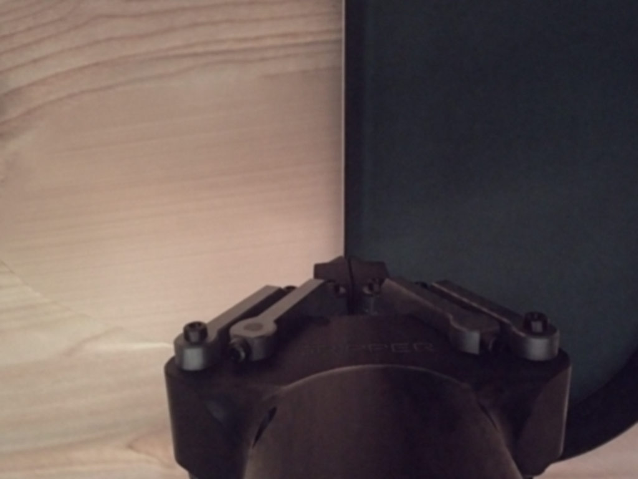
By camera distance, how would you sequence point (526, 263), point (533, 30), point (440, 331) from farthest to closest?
1. point (526, 263)
2. point (533, 30)
3. point (440, 331)

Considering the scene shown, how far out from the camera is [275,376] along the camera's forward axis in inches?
4.52

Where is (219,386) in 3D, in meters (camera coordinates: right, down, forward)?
(-0.021, 0.031, 0.112)

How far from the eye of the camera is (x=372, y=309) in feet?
0.534

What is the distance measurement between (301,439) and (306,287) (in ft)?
0.233

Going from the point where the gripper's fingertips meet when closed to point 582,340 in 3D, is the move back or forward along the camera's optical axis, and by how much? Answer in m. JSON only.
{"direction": "forward", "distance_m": 0.021}

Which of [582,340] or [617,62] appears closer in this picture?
[617,62]

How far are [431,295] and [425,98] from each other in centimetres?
11.3

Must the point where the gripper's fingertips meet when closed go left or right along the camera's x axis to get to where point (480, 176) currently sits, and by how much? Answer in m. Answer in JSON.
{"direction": "right", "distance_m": 0.059}

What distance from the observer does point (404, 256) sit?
24.4cm

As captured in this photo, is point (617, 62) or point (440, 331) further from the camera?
point (617, 62)

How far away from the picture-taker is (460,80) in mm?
222

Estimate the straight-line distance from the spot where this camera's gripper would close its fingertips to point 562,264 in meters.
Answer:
0.102

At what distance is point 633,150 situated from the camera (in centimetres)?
23.1

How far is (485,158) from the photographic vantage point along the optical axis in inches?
9.10

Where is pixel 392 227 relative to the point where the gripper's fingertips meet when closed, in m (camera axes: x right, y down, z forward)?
(0.021, -0.013, 0.004)

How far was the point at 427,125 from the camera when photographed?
0.744ft

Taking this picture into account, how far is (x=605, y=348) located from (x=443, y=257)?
9.5cm

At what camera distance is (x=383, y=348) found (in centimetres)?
12.6

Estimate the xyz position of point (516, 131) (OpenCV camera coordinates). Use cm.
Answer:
(8.5, -4.7, 22.8)

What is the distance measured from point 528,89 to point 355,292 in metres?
0.121

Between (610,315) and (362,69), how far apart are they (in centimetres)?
16.5

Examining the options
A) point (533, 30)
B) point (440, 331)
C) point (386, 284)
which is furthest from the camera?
point (533, 30)

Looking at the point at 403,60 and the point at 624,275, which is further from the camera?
the point at 624,275

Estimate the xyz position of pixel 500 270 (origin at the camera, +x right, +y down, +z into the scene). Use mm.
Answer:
(85, 14, 246)

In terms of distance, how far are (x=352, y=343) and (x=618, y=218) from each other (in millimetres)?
173

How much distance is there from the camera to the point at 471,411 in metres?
0.087
